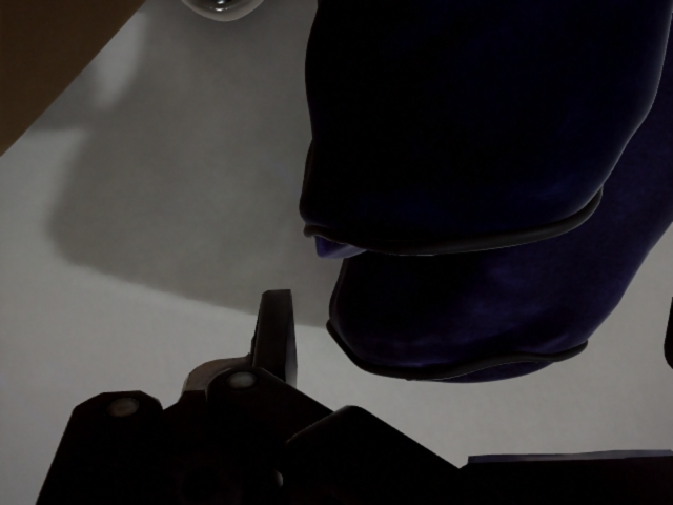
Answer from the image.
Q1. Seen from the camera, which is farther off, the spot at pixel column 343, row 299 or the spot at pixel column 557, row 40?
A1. the spot at pixel column 343, row 299

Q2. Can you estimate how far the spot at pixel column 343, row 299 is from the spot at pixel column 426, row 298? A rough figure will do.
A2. roughly 0.04 m

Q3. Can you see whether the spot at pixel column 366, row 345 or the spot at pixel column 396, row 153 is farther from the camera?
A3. the spot at pixel column 366, row 345

